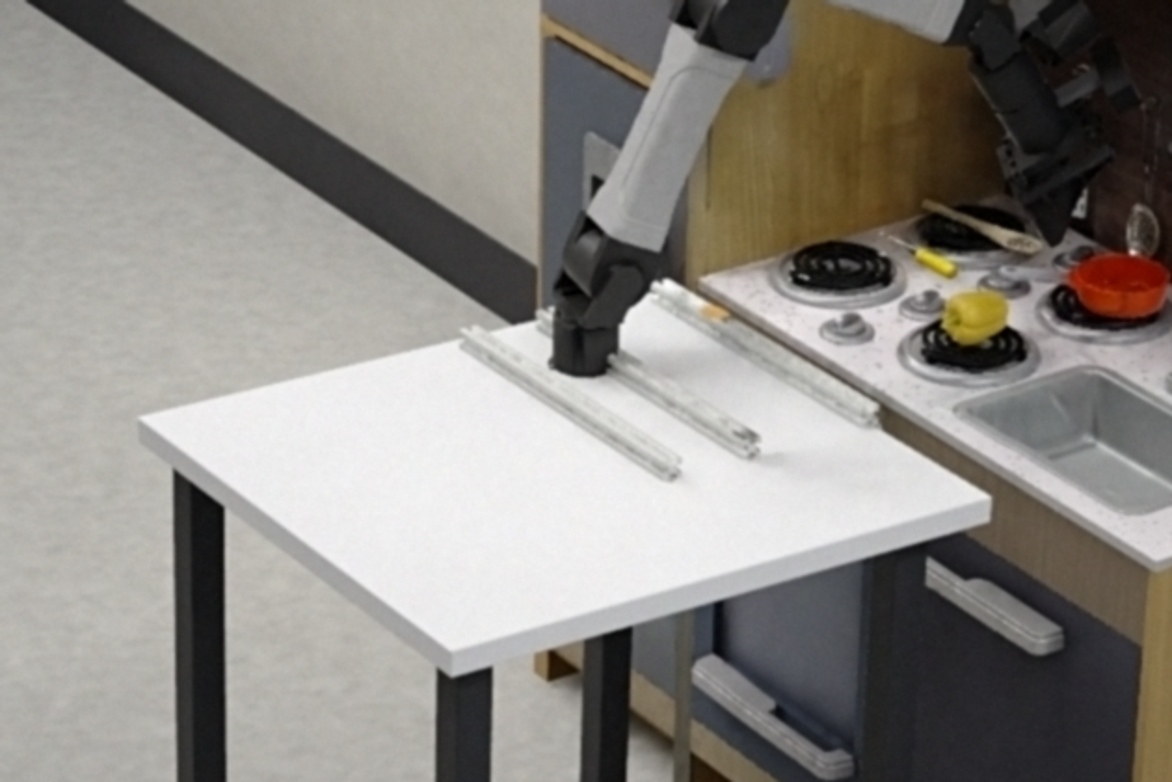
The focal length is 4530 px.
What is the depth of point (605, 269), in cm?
408.5
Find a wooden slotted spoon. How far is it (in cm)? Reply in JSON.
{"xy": [994, 233], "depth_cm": 448.8}
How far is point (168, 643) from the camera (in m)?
4.978
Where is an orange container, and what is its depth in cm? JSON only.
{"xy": [1118, 289], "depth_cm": 438.0}
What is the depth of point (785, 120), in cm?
441.5
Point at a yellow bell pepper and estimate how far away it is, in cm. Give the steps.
Position in the image: (981, 323)
Opposite edges: (943, 317), (1006, 317)
Size in the image = 1006 - 943 = 63 px
Real size ≈ 5.9 cm
Depth = focal length · real size / size in the image = 4530 · 5.9 / 63 = 424.2 cm
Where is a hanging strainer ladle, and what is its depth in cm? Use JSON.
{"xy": [1139, 215], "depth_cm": 444.2}
